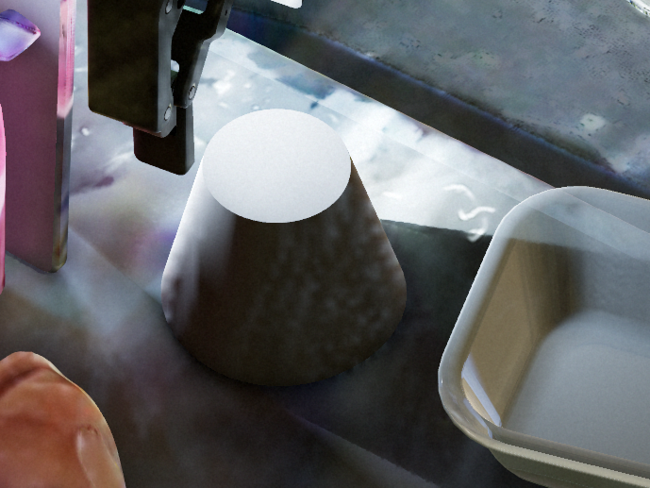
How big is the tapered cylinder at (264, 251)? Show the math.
True size ≈ 10.2 cm
Edge pixels: (213, 137), (322, 379)
Size in pixels = √((322 − 213)² + (379 − 137)²) = 265 px
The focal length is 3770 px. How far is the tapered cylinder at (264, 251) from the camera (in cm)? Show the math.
Depth = focal length × true size ÷ size in pixels = 3770 × 10.2 ÷ 265 = 145.1 cm
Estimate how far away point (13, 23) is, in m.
1.384
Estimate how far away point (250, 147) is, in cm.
141.4
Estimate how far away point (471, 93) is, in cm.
168.0
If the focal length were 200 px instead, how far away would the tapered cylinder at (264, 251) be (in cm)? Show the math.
Depth = focal length × true size ÷ size in pixels = 200 × 10.2 ÷ 265 = 7.7 cm
